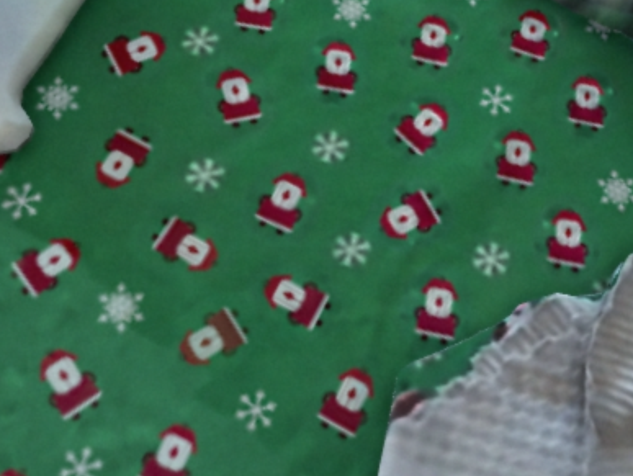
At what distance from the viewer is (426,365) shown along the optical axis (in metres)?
0.179

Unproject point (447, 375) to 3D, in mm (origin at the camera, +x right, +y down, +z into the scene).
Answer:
(41, 45, 180)

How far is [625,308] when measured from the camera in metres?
0.196

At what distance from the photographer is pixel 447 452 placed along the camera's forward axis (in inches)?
6.76

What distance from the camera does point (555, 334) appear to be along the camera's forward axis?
19.0 centimetres

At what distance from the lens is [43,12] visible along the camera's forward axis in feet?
0.617

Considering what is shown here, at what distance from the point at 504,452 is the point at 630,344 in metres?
0.056

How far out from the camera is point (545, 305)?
193 millimetres

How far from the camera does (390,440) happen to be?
16.9cm

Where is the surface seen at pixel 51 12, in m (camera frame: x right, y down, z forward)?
(-0.092, -0.077, 0.189)

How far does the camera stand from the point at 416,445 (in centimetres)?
17.0

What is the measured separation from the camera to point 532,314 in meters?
0.191

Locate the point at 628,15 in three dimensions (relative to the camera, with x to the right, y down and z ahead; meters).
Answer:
(0.114, -0.081, 0.228)
